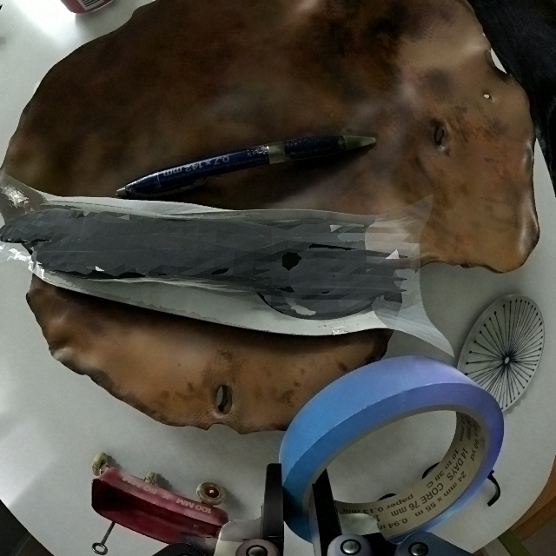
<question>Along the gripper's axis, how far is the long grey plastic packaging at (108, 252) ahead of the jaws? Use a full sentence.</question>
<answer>In the gripper's forward direction, the gap from the tips to the long grey plastic packaging at (108, 252) measures 0.017m.</answer>
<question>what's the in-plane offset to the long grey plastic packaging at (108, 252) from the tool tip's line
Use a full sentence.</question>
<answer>Depth aside, aligning with the long grey plastic packaging at (108, 252) needs a move of 0.076m to the left and 0.090m up.</answer>
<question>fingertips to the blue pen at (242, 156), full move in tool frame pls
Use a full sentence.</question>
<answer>In gripper coordinates, the offset from the fingertips to the blue pen at (242, 156) is 0.024m to the left, 0.135m up and 0.048m forward.</answer>
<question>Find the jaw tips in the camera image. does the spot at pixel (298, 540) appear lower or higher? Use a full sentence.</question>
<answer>The spot at pixel (298, 540) is lower in the camera image.</answer>
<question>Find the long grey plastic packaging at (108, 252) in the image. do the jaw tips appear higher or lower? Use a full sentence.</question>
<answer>The jaw tips are lower in the image.</answer>
